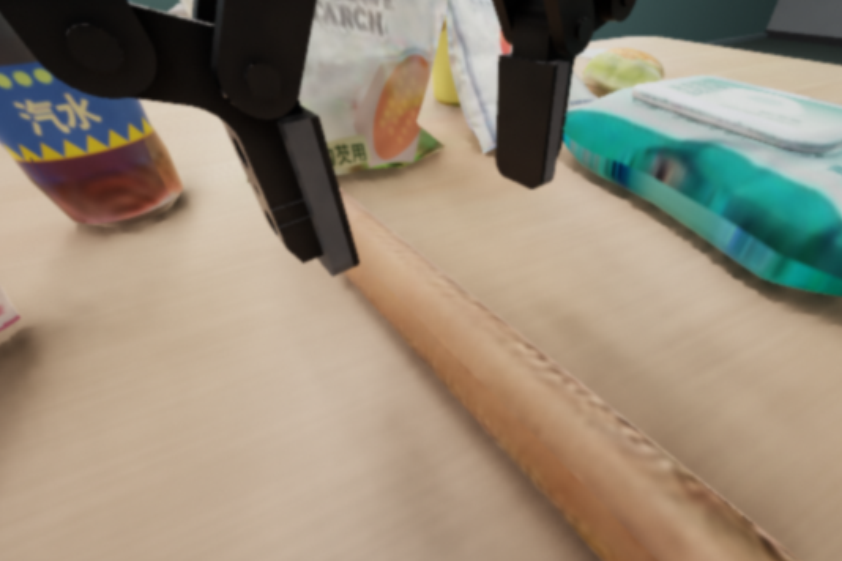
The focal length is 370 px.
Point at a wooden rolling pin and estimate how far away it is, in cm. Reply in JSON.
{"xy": [538, 415], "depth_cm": 9.1}
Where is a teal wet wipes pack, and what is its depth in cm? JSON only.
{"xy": [808, 183], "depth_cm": 13.5}
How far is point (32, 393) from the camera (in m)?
0.131
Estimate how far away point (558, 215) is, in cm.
21.3
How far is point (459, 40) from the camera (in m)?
0.260
